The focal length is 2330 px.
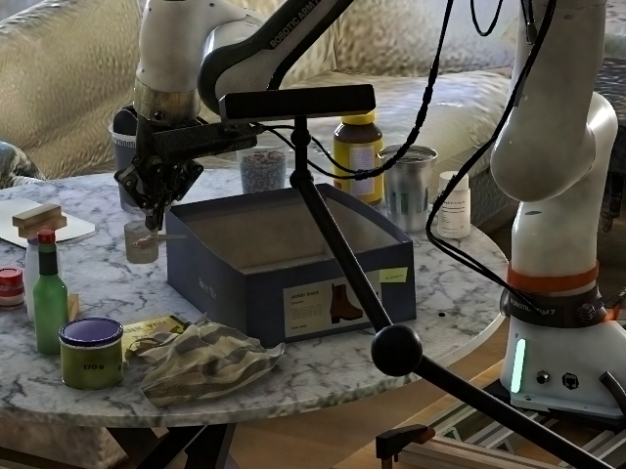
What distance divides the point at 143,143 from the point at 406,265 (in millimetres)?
474

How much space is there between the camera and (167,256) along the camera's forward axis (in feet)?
11.467

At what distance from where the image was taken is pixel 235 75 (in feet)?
9.524

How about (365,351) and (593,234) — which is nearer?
(593,234)

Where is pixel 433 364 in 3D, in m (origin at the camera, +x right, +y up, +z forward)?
(0.129, -0.139, 2.483)

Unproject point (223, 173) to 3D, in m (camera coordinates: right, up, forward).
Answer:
(-0.155, 0.106, 4.017)

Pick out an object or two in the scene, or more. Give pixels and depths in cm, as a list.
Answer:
- translucent scoop (138,235): 312.2 cm
- green cylindrical container (110,369): 313.6 cm
- striped cloth (194,376): 306.6 cm
- green bottle (48,301): 321.9 cm

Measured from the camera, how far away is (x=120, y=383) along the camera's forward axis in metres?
3.158

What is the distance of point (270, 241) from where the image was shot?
11.718 feet

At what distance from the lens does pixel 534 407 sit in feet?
9.915

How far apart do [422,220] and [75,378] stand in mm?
795

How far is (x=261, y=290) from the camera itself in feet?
10.614

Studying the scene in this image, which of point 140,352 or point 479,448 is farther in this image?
point 140,352

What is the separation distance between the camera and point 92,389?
313.4 cm

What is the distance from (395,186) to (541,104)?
0.807m

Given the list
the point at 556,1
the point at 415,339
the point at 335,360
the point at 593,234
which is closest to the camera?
the point at 415,339

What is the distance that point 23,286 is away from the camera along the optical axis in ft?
11.480

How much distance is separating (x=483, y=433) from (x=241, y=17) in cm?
61.8
